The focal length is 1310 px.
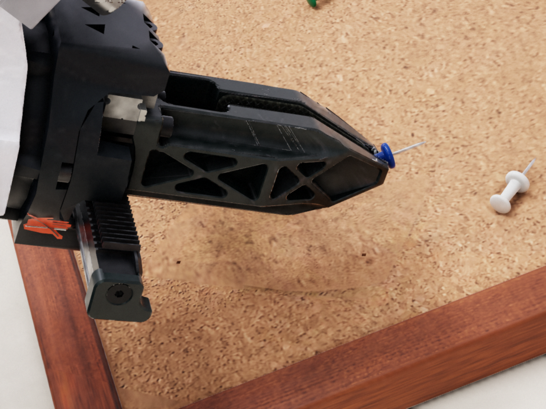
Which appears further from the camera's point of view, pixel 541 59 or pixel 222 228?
pixel 541 59

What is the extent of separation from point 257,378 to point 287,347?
0.015 metres

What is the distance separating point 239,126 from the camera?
35.4 centimetres

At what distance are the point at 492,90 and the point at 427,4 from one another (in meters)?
0.067

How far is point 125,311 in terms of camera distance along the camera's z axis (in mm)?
318

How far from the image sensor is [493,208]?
1.319 ft

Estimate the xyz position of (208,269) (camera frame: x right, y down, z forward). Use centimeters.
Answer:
(-2.0, 2.0, 40.9)

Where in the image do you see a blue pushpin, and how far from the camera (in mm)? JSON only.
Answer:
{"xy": [384, 152], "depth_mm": 381}

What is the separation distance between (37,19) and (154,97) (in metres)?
0.042

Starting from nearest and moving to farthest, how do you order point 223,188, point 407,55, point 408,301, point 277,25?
1. point 223,188
2. point 408,301
3. point 407,55
4. point 277,25

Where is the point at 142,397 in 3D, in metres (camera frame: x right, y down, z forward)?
(-0.037, 0.055, 0.372)

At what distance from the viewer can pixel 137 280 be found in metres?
0.315

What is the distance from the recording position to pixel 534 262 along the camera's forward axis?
0.380m

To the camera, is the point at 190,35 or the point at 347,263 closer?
the point at 347,263

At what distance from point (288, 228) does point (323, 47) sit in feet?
0.344

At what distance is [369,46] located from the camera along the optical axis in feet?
1.606

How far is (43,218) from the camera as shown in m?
0.341

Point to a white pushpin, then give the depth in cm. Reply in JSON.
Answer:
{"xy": [515, 182], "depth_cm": 40.1}

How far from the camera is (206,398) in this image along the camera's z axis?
364mm
